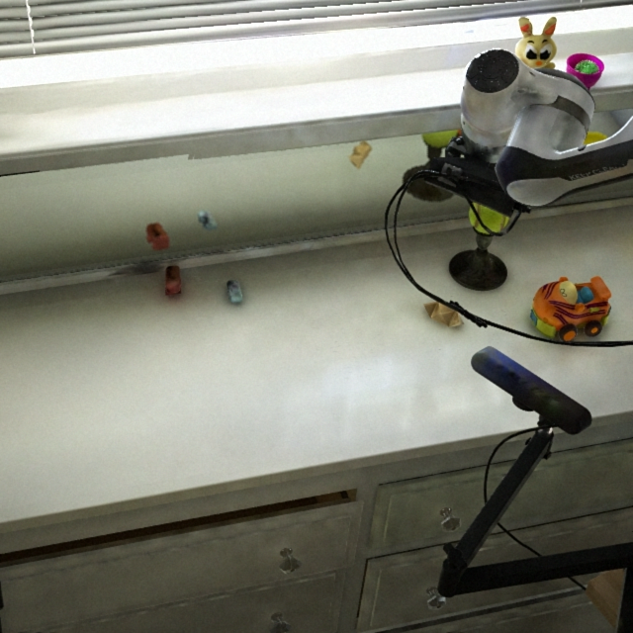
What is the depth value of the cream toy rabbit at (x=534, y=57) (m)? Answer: 2.16
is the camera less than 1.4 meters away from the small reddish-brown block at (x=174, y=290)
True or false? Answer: False.
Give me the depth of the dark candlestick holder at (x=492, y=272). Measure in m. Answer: 2.33
